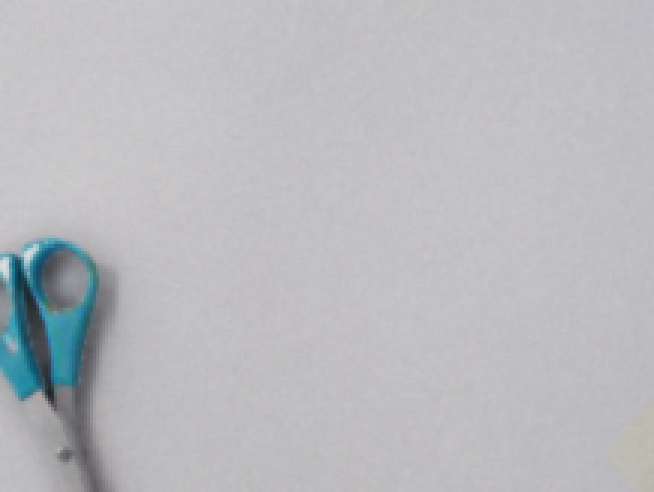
Question: Kindly provide the distance between pixel (501, 110) and pixel (125, 31). Report lengths in cm.
Answer: 16.3 cm

Question: need distance pixel (269, 288) to the blue handled scissors seen at (61, 433)
Report lengths in cm.
Answer: 9.0 cm

Question: What distance separates the blue handled scissors seen at (61, 433) from the camera in cm?
Answer: 16.3 cm

Question: Roughly how far is pixel (510, 249) from pixel (477, 433) in the actual scene in cm?
Answer: 6.6 cm

Question: Depth ordering question: pixel (125, 31) in front of pixel (269, 288) relative to the camera? Yes or no?
Answer: no

Question: Is pixel (501, 110) more in the foreground than pixel (477, 433)? Yes or no?
Answer: no

